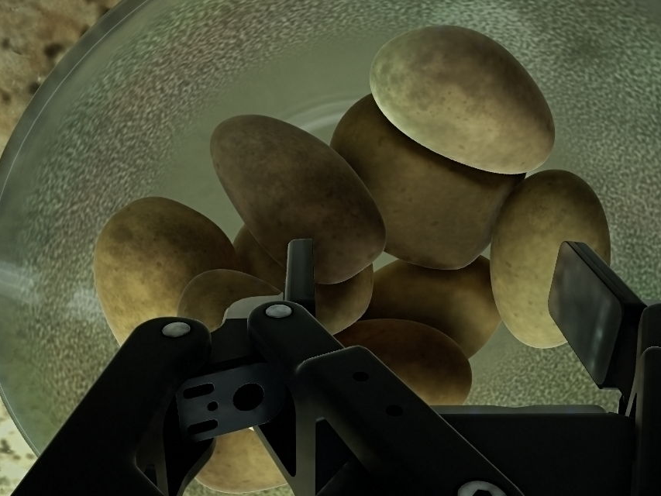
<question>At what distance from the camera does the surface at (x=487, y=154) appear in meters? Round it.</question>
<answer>0.24 m</answer>
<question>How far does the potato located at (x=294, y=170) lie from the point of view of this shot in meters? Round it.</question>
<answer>0.23 m</answer>
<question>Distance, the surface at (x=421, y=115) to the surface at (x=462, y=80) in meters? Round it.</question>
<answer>0.02 m</answer>
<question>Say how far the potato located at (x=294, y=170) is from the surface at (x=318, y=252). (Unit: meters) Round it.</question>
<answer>0.03 m</answer>
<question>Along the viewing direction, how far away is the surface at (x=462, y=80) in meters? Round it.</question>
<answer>0.22 m</answer>
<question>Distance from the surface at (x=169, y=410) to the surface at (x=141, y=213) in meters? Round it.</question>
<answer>0.13 m</answer>
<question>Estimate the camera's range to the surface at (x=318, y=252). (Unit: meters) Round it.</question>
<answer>0.24 m</answer>
